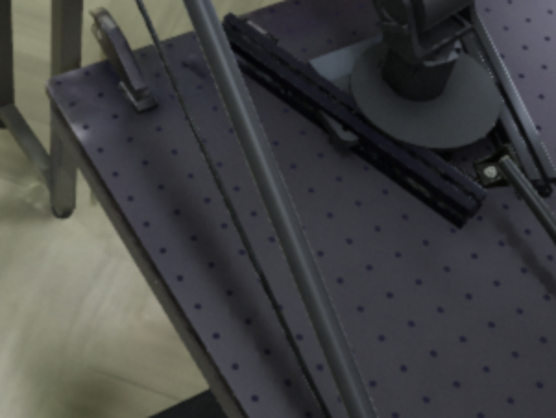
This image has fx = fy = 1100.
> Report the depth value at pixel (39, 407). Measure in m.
1.65
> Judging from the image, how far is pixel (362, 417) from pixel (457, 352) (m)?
0.18
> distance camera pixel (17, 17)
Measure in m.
2.10
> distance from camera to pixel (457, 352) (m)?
0.92
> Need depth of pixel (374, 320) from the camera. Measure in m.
0.92
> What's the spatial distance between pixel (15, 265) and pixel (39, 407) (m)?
0.25
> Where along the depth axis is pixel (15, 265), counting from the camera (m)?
1.78
